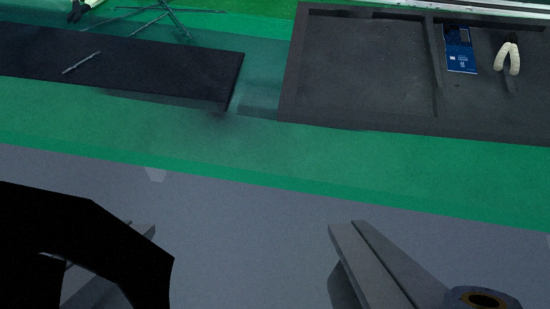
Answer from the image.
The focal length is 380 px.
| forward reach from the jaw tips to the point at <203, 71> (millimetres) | 382 |
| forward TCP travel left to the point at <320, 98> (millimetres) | 352 |
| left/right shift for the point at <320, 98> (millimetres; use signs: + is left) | -66 |
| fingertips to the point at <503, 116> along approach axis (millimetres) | 333 |
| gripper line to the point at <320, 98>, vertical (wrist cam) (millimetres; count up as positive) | 69 |
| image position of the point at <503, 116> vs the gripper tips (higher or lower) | higher |
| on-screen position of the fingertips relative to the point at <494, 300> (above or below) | above |
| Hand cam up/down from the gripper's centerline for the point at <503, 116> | up |
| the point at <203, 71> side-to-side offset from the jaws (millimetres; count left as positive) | 82 |
